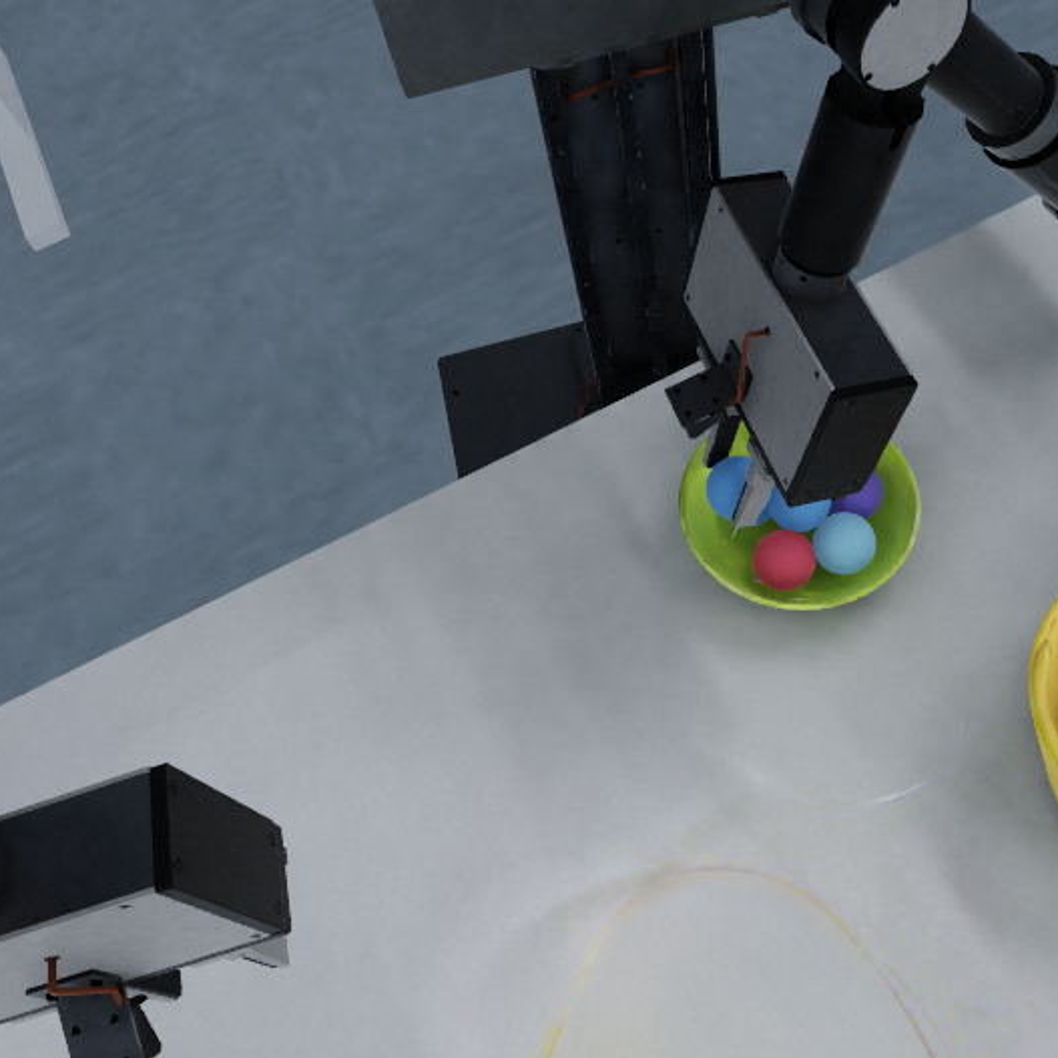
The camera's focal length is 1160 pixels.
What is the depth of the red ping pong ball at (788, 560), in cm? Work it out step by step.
Actual size ~ 3.9 cm
Edges: (752, 560), (815, 560)
Size in pixels = 815 - 752 = 63 px
Depth = focal length * actual size / size in pixels = 1160 * 3.9 / 63 = 71.8 cm
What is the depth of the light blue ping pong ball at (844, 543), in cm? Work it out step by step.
Actual size ~ 3.8 cm
Edges: (813, 543), (875, 543)
Size in pixels = 875 - 813 = 62 px
Depth = focal length * actual size / size in pixels = 1160 * 3.8 / 62 = 71.1 cm
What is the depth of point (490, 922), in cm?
69.0
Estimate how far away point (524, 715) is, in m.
0.75
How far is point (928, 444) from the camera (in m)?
0.80
